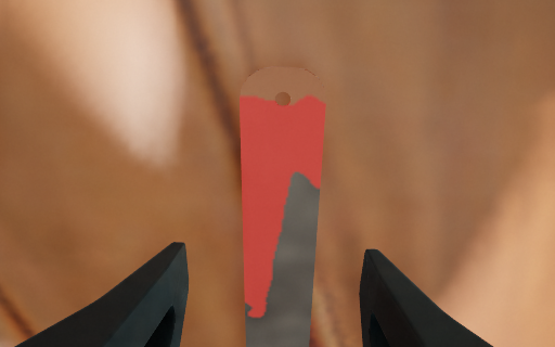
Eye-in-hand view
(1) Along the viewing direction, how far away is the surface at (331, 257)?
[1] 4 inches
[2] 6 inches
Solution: 2
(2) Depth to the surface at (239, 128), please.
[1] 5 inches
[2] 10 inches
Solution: 1
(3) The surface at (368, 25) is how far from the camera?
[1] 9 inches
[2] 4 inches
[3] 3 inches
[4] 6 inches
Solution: 2
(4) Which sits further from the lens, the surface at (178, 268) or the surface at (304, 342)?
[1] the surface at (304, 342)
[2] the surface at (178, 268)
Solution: 1
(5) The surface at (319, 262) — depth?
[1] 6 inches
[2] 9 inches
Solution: 1
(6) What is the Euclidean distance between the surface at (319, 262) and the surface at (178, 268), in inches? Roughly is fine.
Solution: 2 inches
